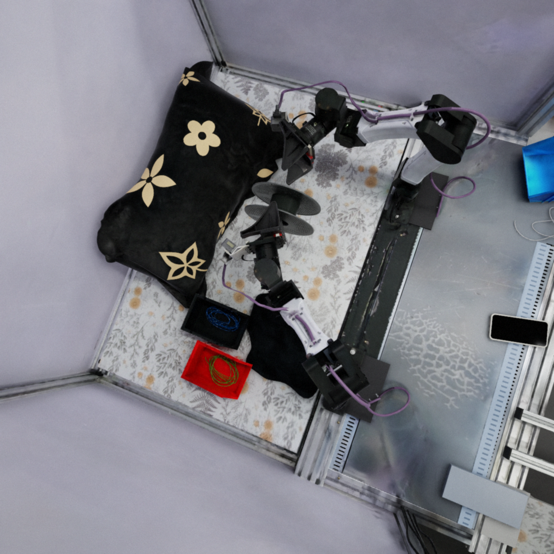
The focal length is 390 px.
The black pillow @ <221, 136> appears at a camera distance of one hundred eleven centimetres.
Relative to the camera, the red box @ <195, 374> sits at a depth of one hundred twenty-two centimetres.
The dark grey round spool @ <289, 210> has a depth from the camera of one hundred three centimetres.
